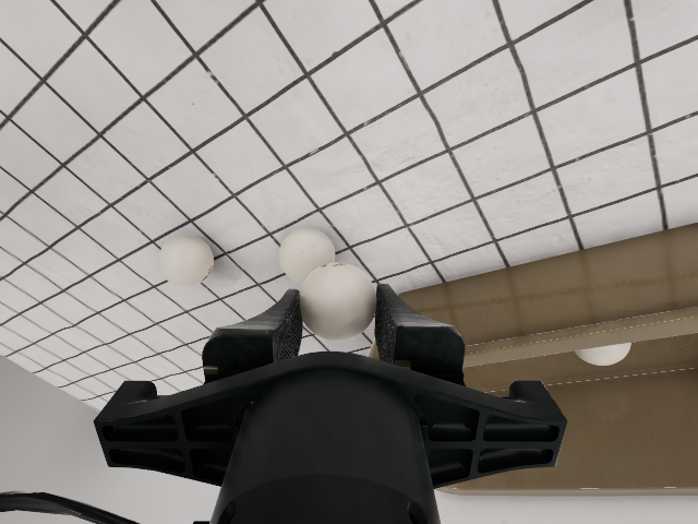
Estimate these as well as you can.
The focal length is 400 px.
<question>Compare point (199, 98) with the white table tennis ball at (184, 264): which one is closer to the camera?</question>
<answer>Point (199, 98)</answer>
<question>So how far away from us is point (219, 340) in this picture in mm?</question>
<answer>134 millimeters</answer>
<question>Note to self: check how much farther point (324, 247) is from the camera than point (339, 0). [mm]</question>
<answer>81 millimeters</answer>
